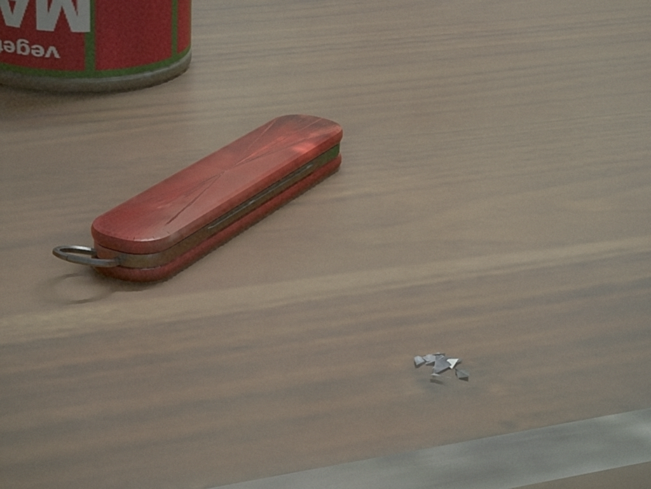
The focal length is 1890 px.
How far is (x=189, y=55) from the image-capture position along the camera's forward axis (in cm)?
53.6

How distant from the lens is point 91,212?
0.435 meters

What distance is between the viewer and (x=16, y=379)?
14.10 inches

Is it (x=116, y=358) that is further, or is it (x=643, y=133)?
(x=643, y=133)

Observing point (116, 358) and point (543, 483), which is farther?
point (116, 358)

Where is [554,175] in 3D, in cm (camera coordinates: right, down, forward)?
(5.7, -1.7, 47.0)

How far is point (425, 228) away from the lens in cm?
43.5

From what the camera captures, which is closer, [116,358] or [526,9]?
[116,358]

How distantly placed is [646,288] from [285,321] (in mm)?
81

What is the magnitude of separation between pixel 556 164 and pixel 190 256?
0.114 m

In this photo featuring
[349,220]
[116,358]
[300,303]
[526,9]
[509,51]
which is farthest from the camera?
[526,9]

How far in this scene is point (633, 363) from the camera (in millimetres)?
375

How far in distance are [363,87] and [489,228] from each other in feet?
0.336

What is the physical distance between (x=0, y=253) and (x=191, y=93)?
117mm

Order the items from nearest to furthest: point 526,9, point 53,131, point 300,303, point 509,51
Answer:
point 300,303
point 53,131
point 509,51
point 526,9

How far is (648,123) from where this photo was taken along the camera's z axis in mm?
510

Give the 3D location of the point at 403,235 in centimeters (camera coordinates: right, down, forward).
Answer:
(1.8, -0.2, 43.1)

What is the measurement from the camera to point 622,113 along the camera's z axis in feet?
1.693

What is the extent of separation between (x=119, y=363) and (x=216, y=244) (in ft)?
0.195

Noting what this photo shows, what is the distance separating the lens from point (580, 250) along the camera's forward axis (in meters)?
0.427

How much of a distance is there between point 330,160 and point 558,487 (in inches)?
6.01

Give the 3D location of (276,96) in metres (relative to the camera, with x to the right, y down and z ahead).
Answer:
(-0.013, -0.041, 0.517)

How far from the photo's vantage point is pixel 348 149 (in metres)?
0.481
